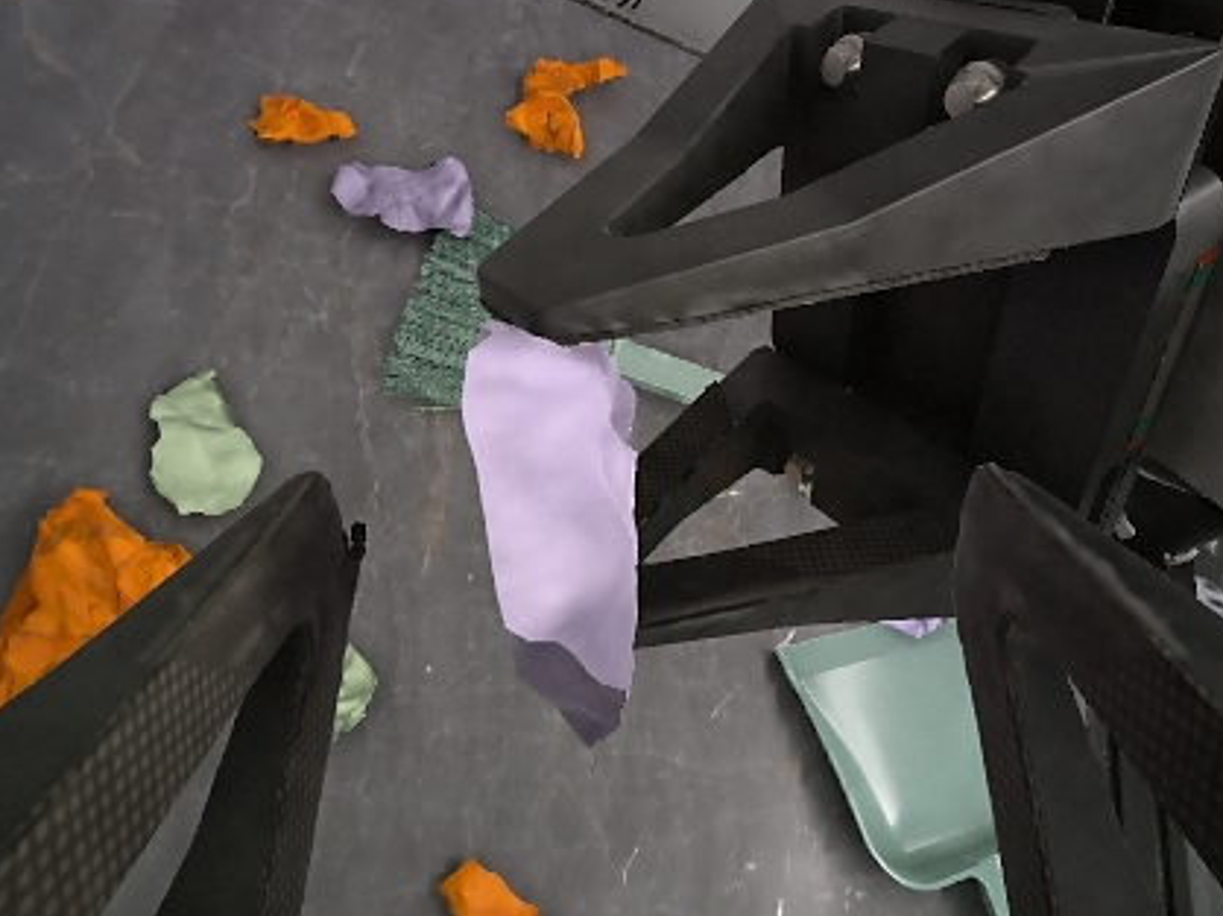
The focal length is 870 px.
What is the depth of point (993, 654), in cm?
8.9
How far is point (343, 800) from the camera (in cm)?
36.1
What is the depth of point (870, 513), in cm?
15.7
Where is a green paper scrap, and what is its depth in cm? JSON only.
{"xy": [220, 472], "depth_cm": 39.6}
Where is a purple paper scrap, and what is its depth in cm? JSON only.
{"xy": [554, 411], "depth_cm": 8.0}
